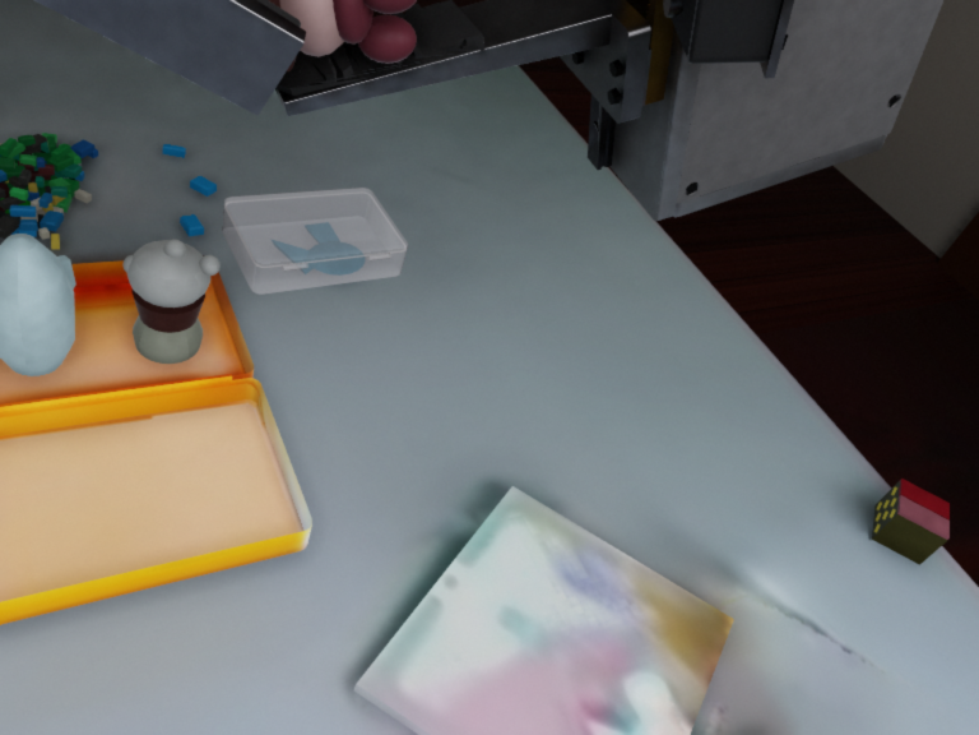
- Compute the depth of the clear tray at [273, 240] in camera coordinates.
- Estimated at 47.6 centimeters.
- How far is the flat pastel rectangle at [593, 623] from where the picture was taken?
- The flat pastel rectangle at [593, 623] sits about 38.2 centimeters away.
- How long is it, the clear tray at [273, 240]?
- Approximately 10.1 centimeters.
